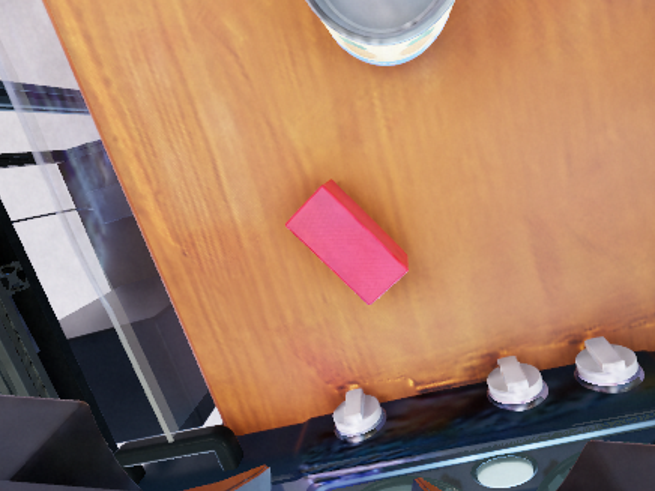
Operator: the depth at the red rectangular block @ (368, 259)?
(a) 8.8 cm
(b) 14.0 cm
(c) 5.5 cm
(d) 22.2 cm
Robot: (d)
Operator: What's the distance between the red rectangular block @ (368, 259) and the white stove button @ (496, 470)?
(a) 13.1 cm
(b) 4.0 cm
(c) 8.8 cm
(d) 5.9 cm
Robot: (a)
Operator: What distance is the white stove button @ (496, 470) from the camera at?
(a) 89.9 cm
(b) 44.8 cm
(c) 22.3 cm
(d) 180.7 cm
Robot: (c)
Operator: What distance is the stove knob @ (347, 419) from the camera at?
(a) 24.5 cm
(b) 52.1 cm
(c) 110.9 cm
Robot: (a)
